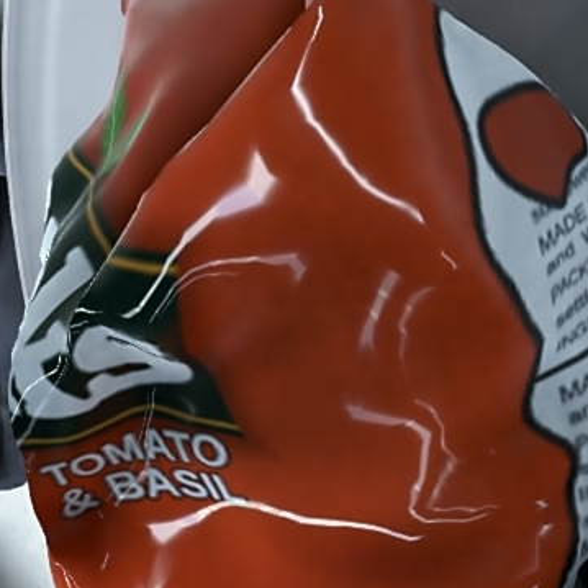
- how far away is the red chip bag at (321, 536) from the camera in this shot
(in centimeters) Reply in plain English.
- 11.9 cm, roughly.
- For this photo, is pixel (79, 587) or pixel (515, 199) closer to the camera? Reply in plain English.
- Looks like pixel (515, 199).
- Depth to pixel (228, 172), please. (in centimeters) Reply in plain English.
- About 9.5 cm from the camera.
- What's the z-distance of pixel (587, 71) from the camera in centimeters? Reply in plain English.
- Maybe 13.5 cm.
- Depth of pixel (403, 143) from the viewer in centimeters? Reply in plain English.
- 9.4 cm or so.
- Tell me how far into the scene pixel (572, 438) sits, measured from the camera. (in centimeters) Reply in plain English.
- It's about 10.9 cm away.
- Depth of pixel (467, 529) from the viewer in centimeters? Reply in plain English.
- Estimated at 11.2 cm.
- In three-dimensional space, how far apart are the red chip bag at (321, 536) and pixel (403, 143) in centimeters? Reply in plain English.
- About 5.0 cm.
